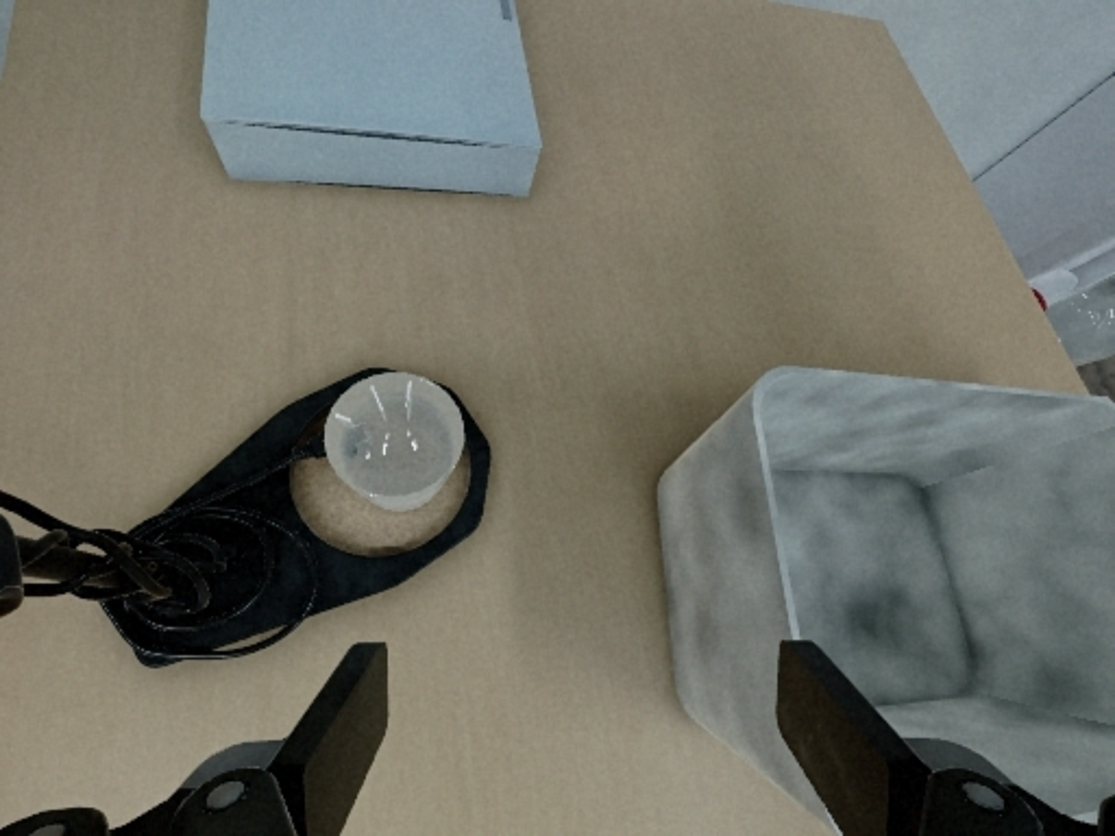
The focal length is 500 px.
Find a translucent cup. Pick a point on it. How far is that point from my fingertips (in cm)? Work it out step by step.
Where the fingertips would meet: pixel (580, 651), depth ~ 12.4 cm
Translucent cup: pixel (401, 410), depth ~ 32.5 cm
Ahead = object depth - fingertip depth = 32.5 - 12.4 = 20.1 cm
Right of the fingertips ~ -10.8 cm
Down from the fingertips ~ -6.3 cm
Distance = sqrt(ahead**2 + right**2 + down**2) = sqrt(20.1**2 + (-10.8)**2 + (-6.3)**2) = 23.7 cm
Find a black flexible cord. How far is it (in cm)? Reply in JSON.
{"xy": [59, 532], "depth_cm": 16.6}
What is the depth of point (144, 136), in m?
0.386
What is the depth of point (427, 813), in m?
0.288
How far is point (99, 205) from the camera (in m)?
0.358
